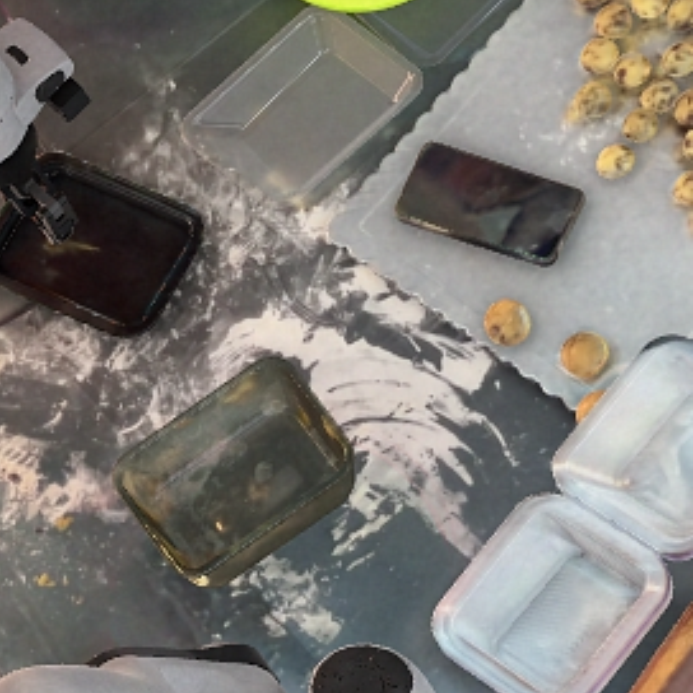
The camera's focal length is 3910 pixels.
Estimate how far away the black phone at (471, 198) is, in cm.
345.0
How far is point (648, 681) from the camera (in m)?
3.037
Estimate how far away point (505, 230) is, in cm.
327.5
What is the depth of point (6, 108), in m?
3.067
